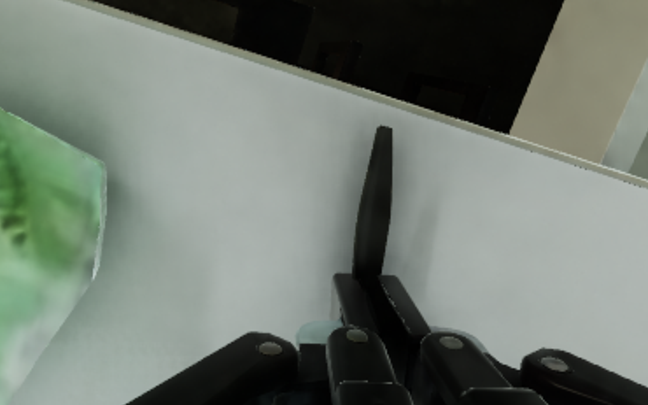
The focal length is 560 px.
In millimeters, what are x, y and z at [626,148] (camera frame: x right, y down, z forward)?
(122, -24, 250)

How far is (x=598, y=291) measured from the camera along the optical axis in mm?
189

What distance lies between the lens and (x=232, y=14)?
0.958m

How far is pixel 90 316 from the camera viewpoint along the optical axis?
17.3 cm

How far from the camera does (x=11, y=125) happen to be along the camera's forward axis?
0.133 meters

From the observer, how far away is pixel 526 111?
32.0 centimetres

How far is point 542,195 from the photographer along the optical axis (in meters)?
0.178

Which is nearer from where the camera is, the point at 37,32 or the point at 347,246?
the point at 37,32

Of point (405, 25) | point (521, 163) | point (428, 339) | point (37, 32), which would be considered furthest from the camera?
point (405, 25)

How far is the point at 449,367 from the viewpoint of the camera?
115mm

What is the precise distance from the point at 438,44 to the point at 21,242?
96.8 cm

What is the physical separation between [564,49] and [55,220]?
264 millimetres

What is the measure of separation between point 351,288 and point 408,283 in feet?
0.110

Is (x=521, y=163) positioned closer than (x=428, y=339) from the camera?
No

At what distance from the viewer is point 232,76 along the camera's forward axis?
0.158 m

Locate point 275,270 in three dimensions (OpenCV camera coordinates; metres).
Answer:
(-0.016, 0.021, 0.175)

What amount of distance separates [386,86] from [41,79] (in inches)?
35.96

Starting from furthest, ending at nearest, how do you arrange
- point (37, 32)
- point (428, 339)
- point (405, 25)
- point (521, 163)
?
point (405, 25)
point (521, 163)
point (37, 32)
point (428, 339)

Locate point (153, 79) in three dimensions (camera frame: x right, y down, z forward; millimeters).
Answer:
(-50, -36, 155)

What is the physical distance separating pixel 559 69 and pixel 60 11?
0.247 m

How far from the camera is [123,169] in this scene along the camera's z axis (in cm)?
16.1

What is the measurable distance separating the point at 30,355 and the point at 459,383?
10.6cm

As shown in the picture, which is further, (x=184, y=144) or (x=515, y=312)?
(x=515, y=312)
